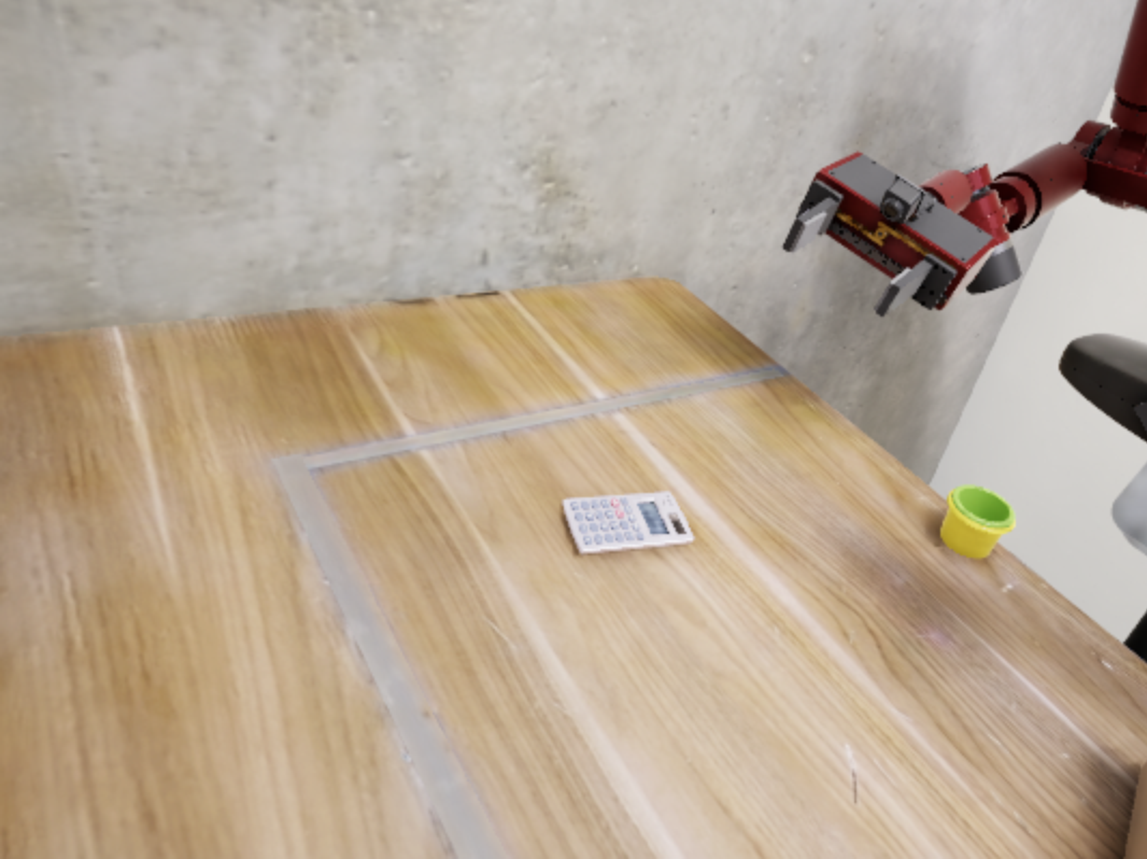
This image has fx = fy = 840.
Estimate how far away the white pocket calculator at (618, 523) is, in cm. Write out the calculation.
True size ≈ 8.7 cm
Opposite edges: (570, 527), (686, 519)
Size in pixels = sqrt((686 - 570)^2 + (527 - 519)^2) = 116 px
Distance = focal length * true size / size in pixels = 840 * 8.7 / 116 = 63.0 cm
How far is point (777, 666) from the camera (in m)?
0.534
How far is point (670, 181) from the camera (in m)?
0.929
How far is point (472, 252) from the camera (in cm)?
84.1
